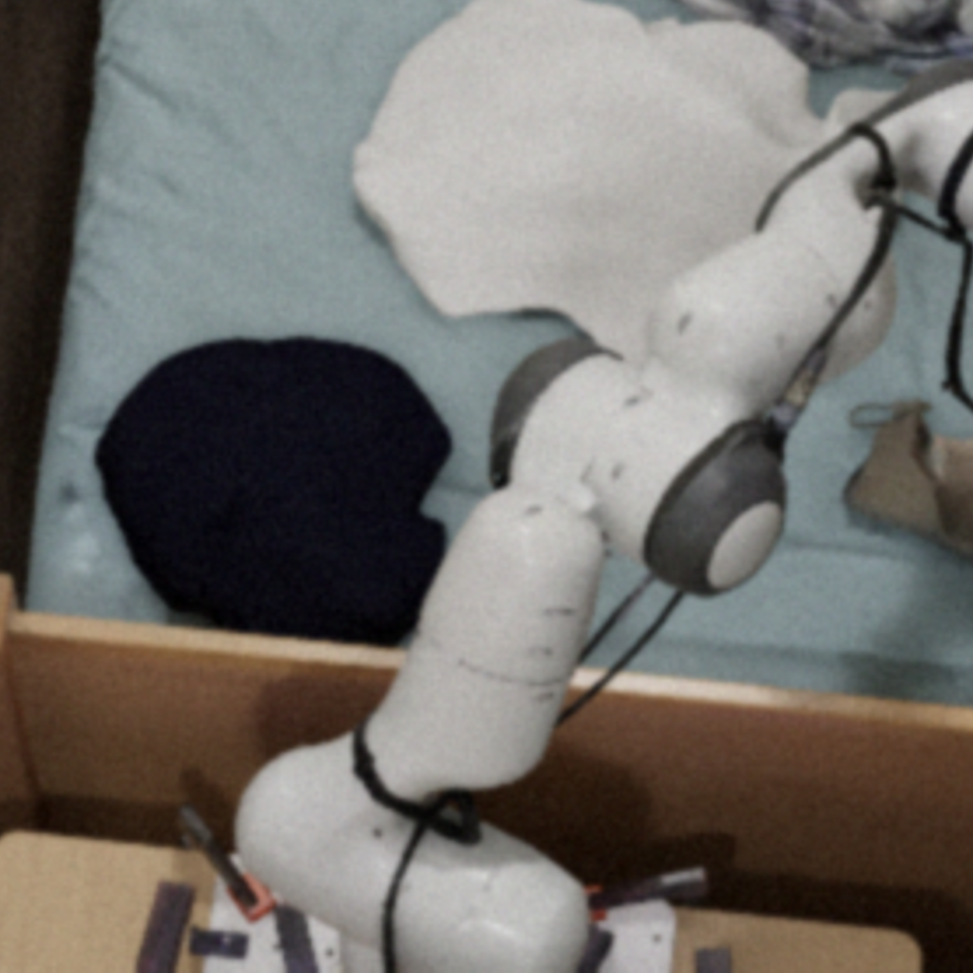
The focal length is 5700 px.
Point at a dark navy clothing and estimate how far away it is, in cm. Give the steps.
Location: (302, 491)
Endpoints: (98, 467), (423, 499)
Apparent size = sqrt((423 - 98)^2 + (499 - 467)^2) = 327 px
Actual size ≈ 25.5 cm
Depth = focal length * actual size / apparent size = 5700 * 25.5 / 327 = 444.5 cm
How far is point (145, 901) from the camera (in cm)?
426.8
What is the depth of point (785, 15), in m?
4.568
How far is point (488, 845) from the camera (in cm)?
382.8
